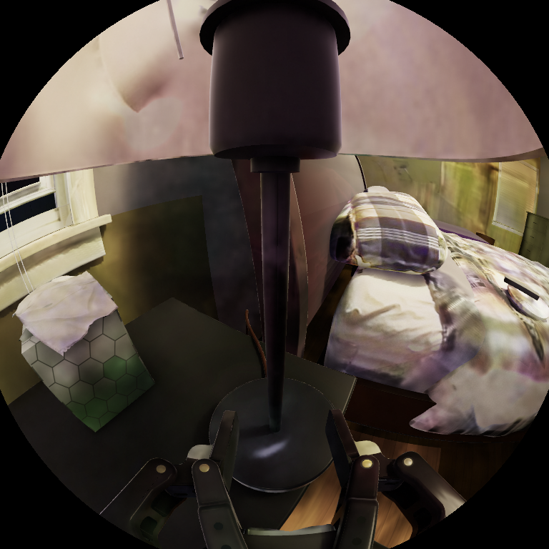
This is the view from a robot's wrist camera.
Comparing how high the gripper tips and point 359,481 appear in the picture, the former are higher.
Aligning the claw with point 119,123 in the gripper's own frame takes 5 inches left and 8 inches up.
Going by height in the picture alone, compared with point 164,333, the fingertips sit lower.
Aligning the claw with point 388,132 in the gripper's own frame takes 3 inches right and 7 inches up.
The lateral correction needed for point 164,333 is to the left.
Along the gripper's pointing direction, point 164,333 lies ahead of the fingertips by 7 inches.
